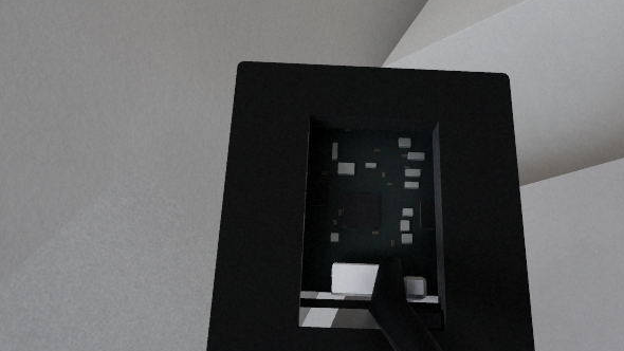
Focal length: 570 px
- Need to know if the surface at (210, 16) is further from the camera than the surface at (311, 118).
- yes
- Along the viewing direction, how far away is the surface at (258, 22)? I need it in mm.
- 753mm
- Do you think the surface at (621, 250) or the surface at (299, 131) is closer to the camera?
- the surface at (299, 131)
